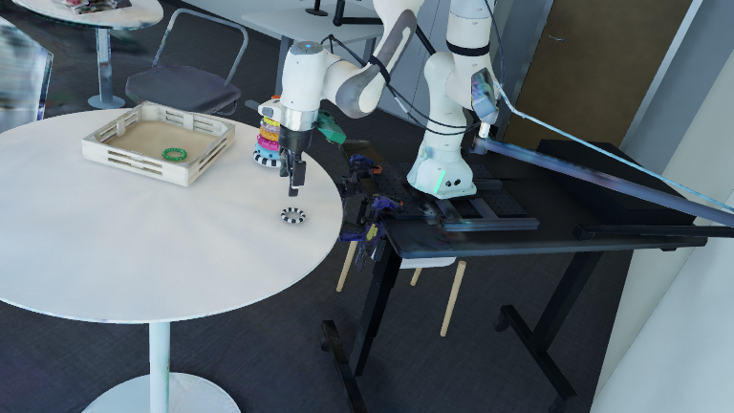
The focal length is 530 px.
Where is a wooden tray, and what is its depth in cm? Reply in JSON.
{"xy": [153, 134], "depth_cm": 152.1}
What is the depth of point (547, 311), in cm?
234.1
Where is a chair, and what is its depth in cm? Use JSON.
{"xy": [183, 88], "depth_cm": 263.8}
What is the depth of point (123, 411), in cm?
192.8
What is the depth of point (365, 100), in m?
1.124
